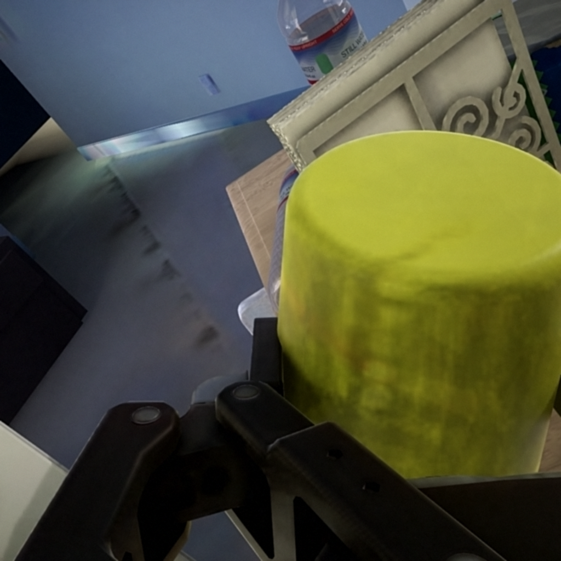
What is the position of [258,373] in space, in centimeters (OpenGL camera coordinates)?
(-0.5, -1.9, -13.2)

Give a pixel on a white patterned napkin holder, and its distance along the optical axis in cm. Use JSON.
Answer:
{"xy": [449, 34], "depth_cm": 37.9}

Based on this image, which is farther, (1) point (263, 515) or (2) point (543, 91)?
(2) point (543, 91)

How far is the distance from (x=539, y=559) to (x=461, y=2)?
1.227 feet

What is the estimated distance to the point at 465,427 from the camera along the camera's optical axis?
124 millimetres

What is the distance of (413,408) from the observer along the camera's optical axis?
12.2cm

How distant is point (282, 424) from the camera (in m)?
0.11

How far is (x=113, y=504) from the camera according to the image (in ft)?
0.30

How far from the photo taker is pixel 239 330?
2.07m

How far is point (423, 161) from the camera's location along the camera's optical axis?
136 mm

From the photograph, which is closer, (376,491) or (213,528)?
(376,491)

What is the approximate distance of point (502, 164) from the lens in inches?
5.30

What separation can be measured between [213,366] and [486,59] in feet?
5.55

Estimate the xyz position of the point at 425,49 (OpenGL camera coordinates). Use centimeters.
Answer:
(8.6, 13.8, -37.7)

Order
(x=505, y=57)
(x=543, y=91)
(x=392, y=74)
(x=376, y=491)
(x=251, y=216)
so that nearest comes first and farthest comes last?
(x=376, y=491) → (x=392, y=74) → (x=505, y=57) → (x=543, y=91) → (x=251, y=216)

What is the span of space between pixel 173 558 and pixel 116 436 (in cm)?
2.6

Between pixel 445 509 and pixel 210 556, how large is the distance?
61.88 inches

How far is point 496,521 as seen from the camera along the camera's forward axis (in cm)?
8.9
